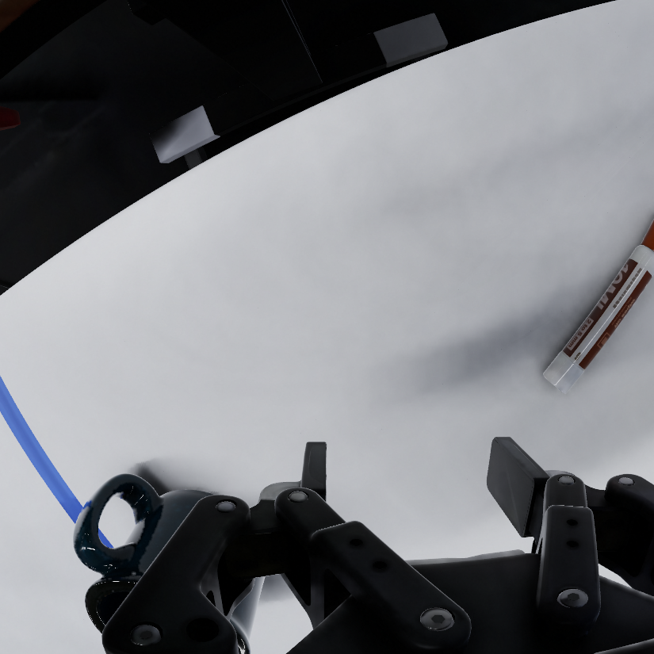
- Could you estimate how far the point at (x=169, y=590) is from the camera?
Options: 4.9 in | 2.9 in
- 2.9 in
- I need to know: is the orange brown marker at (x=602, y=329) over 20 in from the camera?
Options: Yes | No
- No
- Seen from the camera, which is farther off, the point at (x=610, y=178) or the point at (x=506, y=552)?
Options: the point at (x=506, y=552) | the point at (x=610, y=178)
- the point at (x=610, y=178)
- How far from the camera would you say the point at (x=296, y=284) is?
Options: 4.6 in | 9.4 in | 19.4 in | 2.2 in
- 9.4 in
